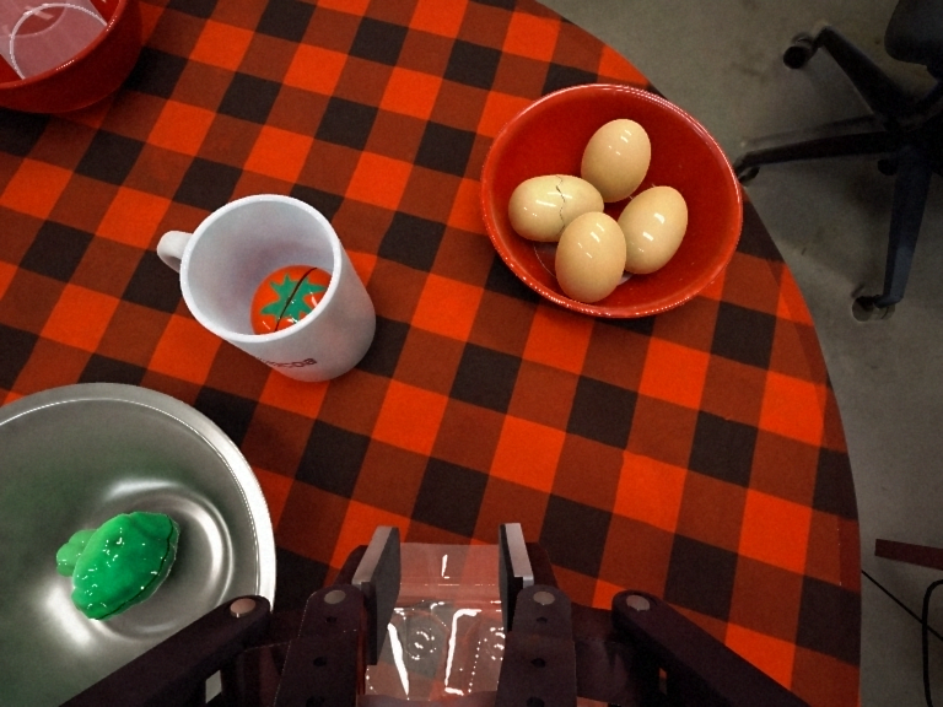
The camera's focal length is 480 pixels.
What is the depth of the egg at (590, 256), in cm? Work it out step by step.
Actual size ≈ 5.7 cm
Edge pixels: (590, 212), (590, 301)
Apparent size = 301 − 212 = 89 px
Depth = focal length × actual size / apparent size = 480 × 5.7 / 89 = 30.7 cm
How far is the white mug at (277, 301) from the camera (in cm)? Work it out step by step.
Actual size ≈ 11.7 cm
Edge pixels: (225, 205), (321, 381)
Apparent size = √((321 − 225)² + (381 − 205)²) = 200 px
Depth = focal length × actual size / apparent size = 480 × 11.7 / 200 = 28.1 cm
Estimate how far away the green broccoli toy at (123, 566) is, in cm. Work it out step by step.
Actual size ≈ 4.2 cm
Edge pixels: (103, 525), (137, 593)
Apparent size = √((137 − 103)² + (593 − 525)²) = 76 px
Depth = focal length × actual size / apparent size = 480 × 4.2 / 76 = 26.5 cm
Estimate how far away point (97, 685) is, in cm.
8.3
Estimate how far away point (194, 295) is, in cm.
24.5
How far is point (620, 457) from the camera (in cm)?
31.7
